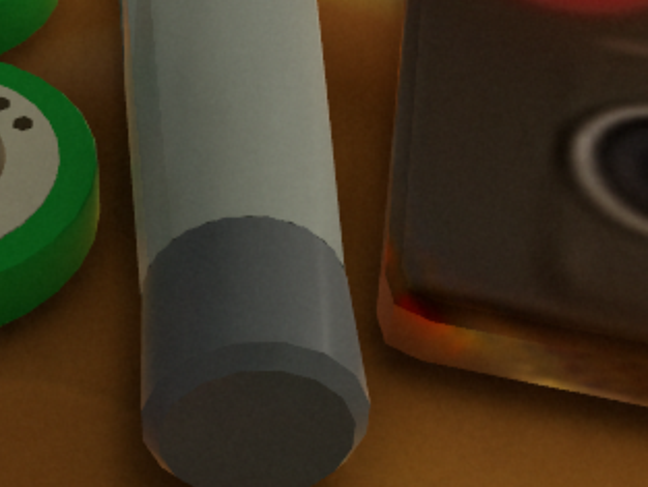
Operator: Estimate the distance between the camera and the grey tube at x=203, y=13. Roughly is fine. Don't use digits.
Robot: twenty centimetres
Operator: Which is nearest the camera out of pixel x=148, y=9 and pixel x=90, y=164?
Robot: pixel x=90, y=164
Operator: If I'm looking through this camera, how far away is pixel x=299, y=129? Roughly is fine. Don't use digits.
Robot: eighteen centimetres
